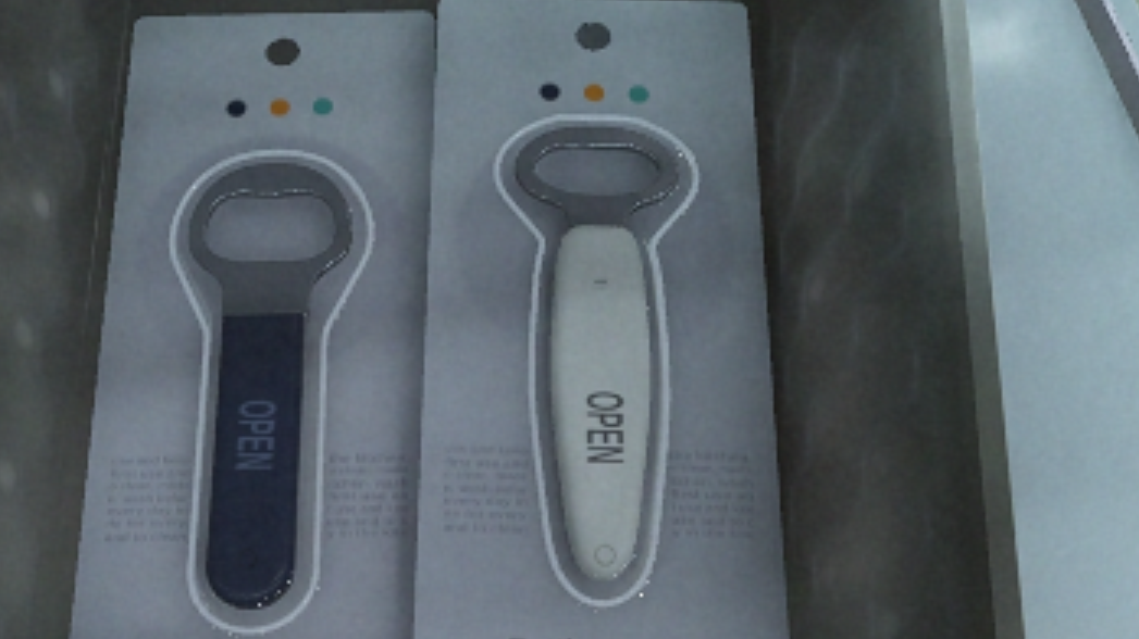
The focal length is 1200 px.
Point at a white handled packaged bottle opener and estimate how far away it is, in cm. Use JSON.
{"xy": [543, 490], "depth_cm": 23.7}
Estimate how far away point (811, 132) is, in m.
0.259
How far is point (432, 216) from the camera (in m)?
0.260
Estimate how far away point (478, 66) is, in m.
0.273
